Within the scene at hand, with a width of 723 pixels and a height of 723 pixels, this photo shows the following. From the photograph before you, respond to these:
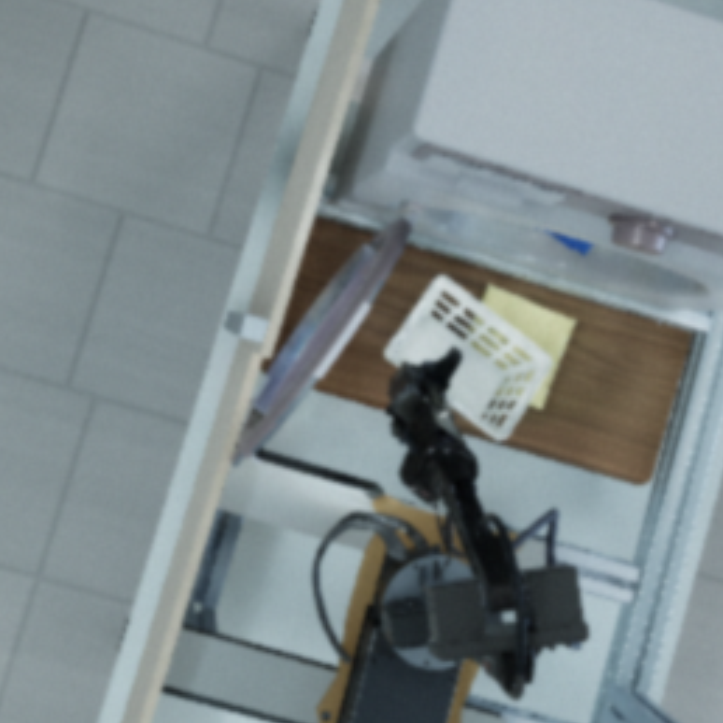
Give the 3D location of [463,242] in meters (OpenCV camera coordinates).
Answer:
(0.101, -0.119, 1.307)

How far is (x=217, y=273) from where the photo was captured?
2215 millimetres

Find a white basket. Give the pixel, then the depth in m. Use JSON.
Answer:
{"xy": [427, 343], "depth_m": 1.371}

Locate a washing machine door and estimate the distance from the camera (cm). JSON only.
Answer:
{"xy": [362, 276], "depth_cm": 109.2}

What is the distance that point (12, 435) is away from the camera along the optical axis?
2.18 metres

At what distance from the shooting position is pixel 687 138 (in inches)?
36.02

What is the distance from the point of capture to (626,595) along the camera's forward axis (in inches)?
54.76

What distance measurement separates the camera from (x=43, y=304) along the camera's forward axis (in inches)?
85.74

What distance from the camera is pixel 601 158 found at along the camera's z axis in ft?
2.98

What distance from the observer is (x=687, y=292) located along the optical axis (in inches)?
47.78

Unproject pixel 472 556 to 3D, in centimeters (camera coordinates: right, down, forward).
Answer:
(7.8, 13.6, 96.5)

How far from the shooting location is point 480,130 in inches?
35.21
